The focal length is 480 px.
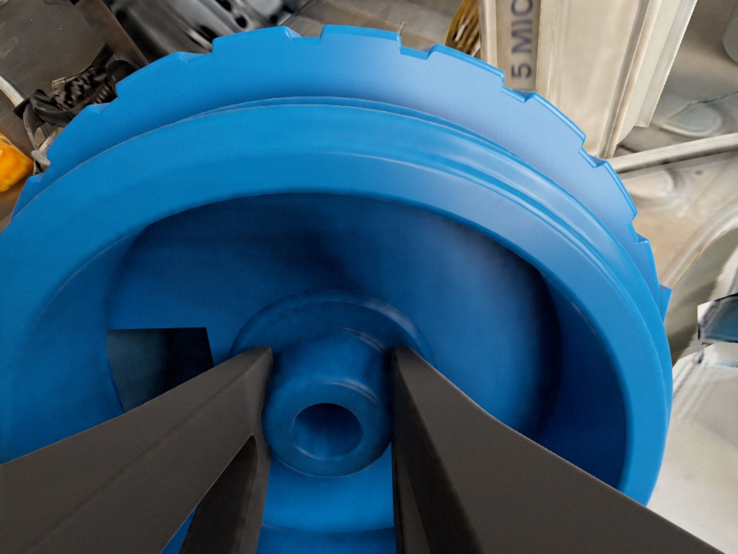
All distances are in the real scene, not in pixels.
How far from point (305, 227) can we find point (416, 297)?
20mm

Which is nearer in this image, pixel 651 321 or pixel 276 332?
pixel 651 321

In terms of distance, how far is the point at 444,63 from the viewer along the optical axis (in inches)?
2.35

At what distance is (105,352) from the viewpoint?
7.9cm

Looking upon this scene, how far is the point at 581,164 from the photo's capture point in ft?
0.213

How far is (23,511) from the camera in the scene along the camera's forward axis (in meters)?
0.029

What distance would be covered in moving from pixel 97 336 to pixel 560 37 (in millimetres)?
199

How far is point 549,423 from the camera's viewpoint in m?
0.083

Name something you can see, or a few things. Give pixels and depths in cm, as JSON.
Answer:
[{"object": "white tube", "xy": [698, 146], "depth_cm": 23.4}]

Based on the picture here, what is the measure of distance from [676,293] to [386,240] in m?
0.249

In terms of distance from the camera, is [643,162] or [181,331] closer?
[181,331]

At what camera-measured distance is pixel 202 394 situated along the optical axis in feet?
0.169

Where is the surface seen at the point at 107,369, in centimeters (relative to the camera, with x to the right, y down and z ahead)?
(-4.4, 1.6, 8.0)

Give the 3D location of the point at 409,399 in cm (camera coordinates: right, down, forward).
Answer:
(0.4, 1.3, 5.0)

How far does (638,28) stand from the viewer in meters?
0.184

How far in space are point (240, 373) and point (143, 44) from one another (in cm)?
34.0

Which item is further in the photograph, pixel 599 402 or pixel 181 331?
pixel 181 331

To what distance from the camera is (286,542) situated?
95 mm
